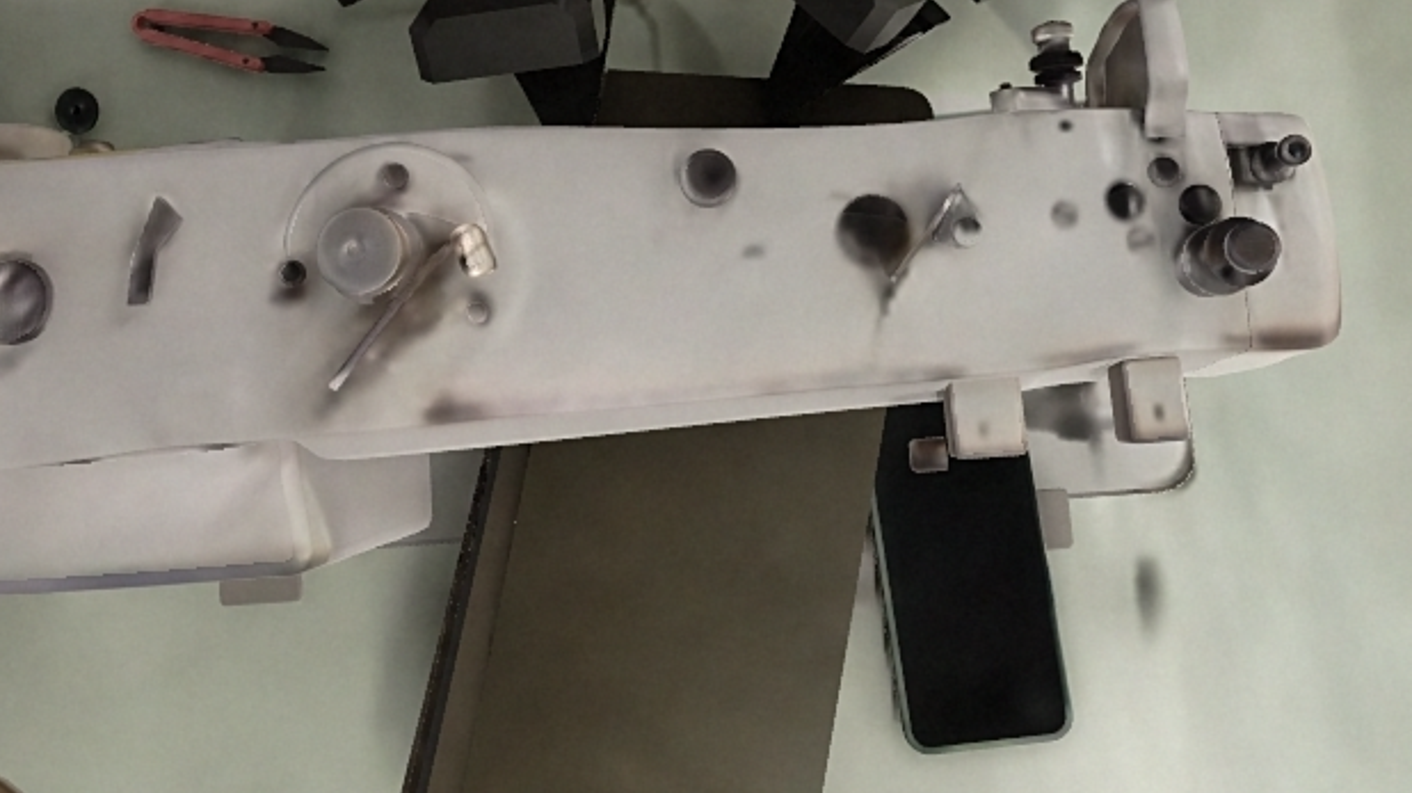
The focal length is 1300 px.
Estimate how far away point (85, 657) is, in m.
0.624
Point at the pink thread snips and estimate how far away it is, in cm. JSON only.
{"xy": [236, 58], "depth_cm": 65.0}
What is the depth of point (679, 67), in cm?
63.8
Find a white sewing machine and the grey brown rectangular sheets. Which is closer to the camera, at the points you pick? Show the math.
White sewing machine: at (250, 366), depth ~ 40.3 cm
Grey brown rectangular sheets: at (595, 743), depth ~ 51.2 cm
Compare the depths: 40.3 < 51.2
Closer to the camera: white sewing machine
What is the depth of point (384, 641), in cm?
61.2
